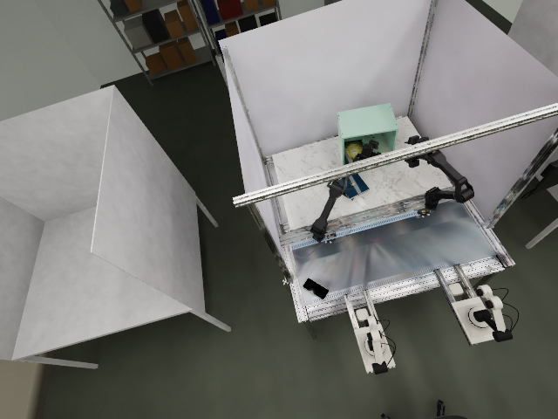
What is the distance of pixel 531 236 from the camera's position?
2476mm

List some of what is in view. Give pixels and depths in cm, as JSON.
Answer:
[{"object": "mint green shelf", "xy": [385, 120], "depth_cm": 193.9}, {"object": "smartphone", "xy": [312, 285], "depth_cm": 182.6}]

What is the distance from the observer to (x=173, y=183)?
2193 mm

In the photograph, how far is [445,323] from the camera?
7.467ft

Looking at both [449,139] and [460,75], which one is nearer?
[449,139]

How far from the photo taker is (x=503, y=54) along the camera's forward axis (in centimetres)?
136.4

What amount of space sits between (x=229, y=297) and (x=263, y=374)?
0.683m

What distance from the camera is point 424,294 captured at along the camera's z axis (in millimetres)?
2406

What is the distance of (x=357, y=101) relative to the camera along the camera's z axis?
220.6 cm

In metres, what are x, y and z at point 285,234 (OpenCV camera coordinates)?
(0.044, 0.167, 2.054)

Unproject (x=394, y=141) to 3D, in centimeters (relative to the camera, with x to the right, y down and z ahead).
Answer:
(74.9, -43.8, 198.4)

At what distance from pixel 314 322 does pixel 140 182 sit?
166.9 centimetres

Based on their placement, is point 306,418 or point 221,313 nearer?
point 306,418

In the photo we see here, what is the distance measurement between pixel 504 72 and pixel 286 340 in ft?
7.149

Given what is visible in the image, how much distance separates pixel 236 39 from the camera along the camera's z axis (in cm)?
167.8

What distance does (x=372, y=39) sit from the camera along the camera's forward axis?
1.843 metres

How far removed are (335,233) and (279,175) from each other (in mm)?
641

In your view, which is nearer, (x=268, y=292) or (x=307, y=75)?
(x=307, y=75)
